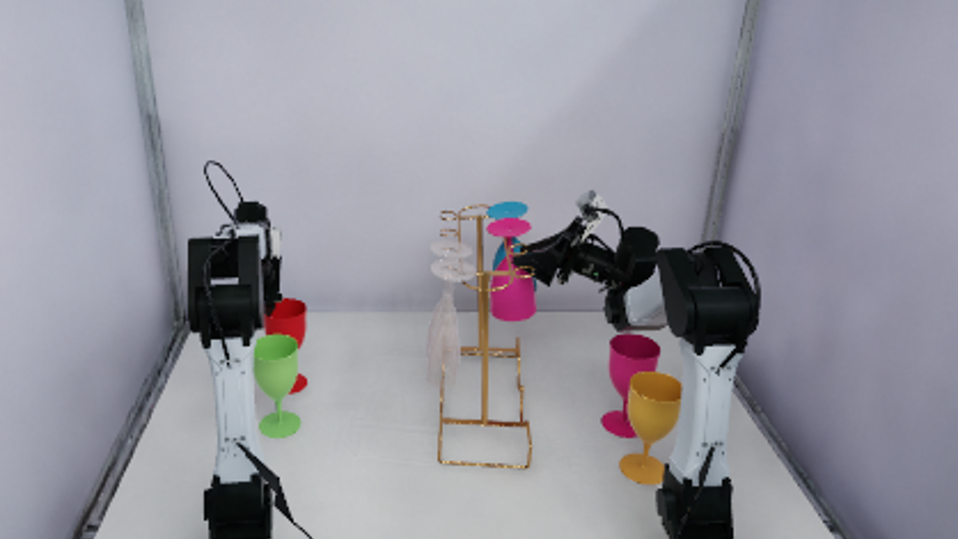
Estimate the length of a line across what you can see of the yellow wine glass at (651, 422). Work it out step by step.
Actual span ≈ 18.5 cm
Endpoints: (643, 483), (658, 372)
Apparent span = √((658 - 643)² + (483 - 372)²) = 112 px
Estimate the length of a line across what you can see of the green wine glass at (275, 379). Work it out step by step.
Actual span ≈ 18.3 cm
Endpoints: (274, 335), (277, 437)
Apparent span = √((277 - 274)² + (437 - 335)²) = 102 px
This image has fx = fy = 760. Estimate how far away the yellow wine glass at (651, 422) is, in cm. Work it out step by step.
Distance from the camera = focal length × actual span / apparent span = 760 × 18.5 / 112 = 125.5 cm
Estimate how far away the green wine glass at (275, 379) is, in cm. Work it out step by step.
Distance from the camera = focal length × actual span / apparent span = 760 × 18.3 / 102 = 136.4 cm
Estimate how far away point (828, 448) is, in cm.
124.7
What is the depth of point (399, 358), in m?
1.563
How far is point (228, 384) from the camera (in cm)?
97.7
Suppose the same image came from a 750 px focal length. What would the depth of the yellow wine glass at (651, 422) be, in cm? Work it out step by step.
Distance from the camera = focal length × actual span / apparent span = 750 × 18.5 / 112 = 123.9 cm
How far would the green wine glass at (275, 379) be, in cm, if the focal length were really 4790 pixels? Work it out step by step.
Distance from the camera = focal length × actual span / apparent span = 4790 × 18.3 / 102 = 859.4 cm
